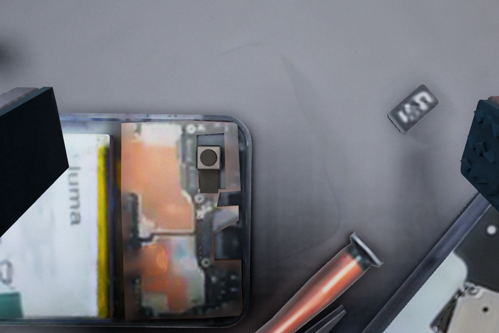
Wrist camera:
> I want to know the distance between the gripper fingertips and the copper screwdriver seen at (327, 276). Measure in centimetres. Answer in a sentence.
That's about 6.5 cm.
> For alignment with the point at (200, 305), what lateral step should the arm take (centimetres)? Tell me briefly.
About 2.0 cm left, I think.
> Relative to the hand, does the point at (186, 271) fall on the left or right? Answer in a sentence.
That's left.
> Do the fingers need to come up or go down in the wrist cam's view to aim at the point at (186, 271)? Tell me briefly.
Down, in its own frame.
